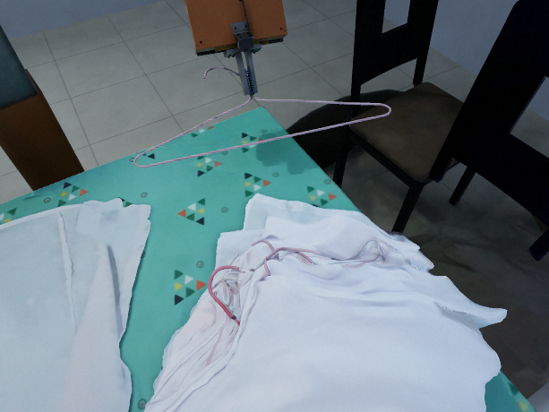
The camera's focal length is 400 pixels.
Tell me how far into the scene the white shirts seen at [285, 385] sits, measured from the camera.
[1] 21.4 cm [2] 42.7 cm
[2]
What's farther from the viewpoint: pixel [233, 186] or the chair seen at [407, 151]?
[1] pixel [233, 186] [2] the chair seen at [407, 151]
[2]
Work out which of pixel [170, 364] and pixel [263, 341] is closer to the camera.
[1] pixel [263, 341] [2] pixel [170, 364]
[1]
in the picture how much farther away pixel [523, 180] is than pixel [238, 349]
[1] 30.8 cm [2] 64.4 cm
[2]
